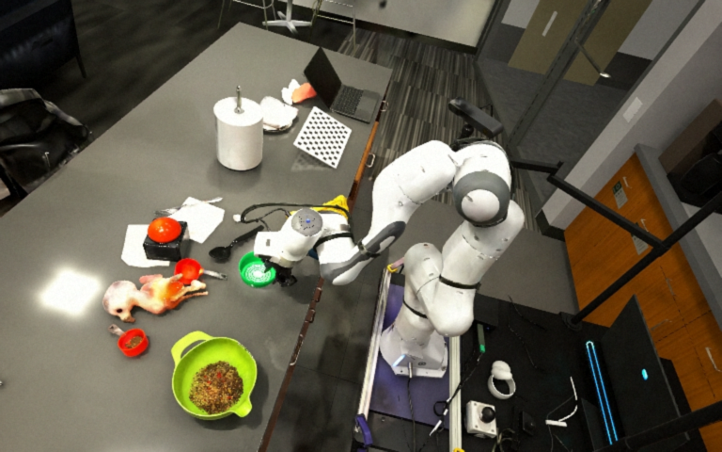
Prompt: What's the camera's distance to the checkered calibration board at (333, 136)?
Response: 176 cm

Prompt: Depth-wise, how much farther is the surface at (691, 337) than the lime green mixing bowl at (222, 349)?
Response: 68 cm

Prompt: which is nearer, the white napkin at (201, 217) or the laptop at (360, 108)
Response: the white napkin

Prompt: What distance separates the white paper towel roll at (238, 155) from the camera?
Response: 146 cm

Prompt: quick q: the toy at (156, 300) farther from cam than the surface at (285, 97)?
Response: no

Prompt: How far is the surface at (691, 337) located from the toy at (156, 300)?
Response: 210 cm

